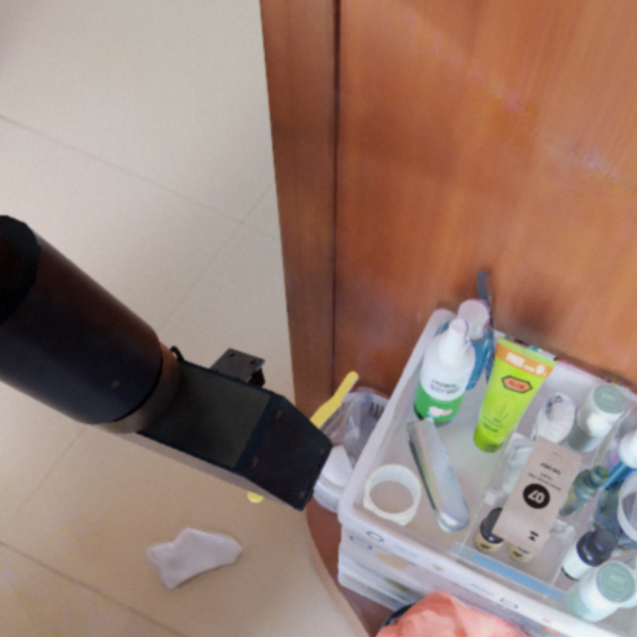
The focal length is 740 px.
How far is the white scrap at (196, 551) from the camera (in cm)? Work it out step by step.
True span ≈ 8.9 cm
Edges: (159, 569), (226, 538)
Span in the image = √((226 − 159)² + (569 − 538)²) = 74 px
Distance from the camera = focal length × true span / span in the image = 740 × 8.9 / 74 = 89.0 cm
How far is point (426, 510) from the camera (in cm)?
62.1
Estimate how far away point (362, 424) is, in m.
0.828
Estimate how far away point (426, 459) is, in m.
0.618
